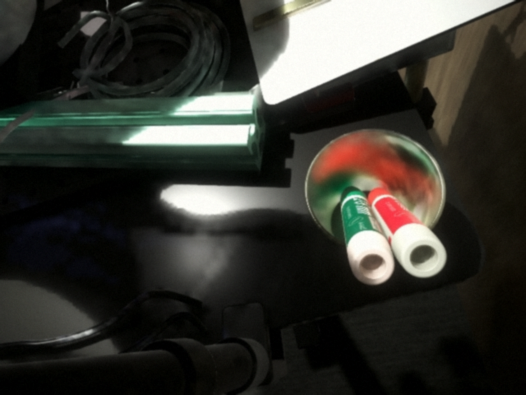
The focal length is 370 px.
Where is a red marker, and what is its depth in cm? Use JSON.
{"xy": [403, 230], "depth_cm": 14.2}
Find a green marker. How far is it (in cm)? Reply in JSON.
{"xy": [357, 215], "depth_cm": 17.5}
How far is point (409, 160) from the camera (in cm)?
20.9
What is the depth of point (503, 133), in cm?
66.0
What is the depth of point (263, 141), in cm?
27.9
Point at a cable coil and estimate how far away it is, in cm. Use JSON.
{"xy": [93, 49], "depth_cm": 33.6}
